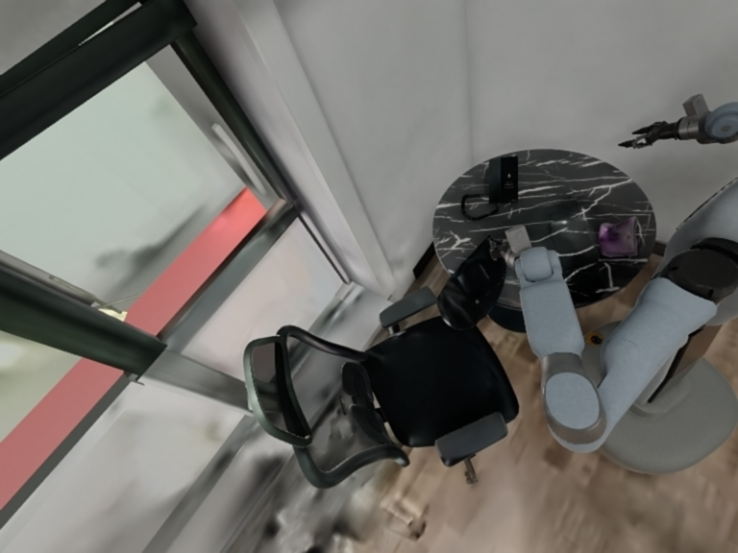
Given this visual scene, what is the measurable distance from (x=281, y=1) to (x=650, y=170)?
167.9 centimetres

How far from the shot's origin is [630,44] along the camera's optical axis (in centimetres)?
126.2

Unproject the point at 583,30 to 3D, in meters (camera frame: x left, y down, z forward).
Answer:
(-0.824, -0.946, 1.316)

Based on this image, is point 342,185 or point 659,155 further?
point 659,155

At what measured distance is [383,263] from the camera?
1.823 m

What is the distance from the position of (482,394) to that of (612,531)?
30.58 inches

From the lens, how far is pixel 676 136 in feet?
3.561

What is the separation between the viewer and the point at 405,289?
2197mm

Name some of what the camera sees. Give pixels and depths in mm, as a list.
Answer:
- phone handset (492, 183): 1467 mm
- chair (454, 385): 1390 mm
- purple folded cloth (619, 239): 1221 mm
- black desk phone (508, 167): 1453 mm

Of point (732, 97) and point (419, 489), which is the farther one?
point (419, 489)

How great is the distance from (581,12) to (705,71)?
0.474 m

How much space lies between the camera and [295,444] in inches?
34.65

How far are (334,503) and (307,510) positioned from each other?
0.498 ft

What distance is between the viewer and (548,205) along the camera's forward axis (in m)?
1.401

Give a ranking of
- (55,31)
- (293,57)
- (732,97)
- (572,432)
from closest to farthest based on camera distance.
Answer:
(572,432)
(55,31)
(293,57)
(732,97)

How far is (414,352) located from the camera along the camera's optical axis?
1.505 metres

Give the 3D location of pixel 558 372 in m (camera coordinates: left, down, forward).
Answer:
(-0.333, 0.168, 0.601)

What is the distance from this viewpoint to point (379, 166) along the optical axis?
1.480 meters
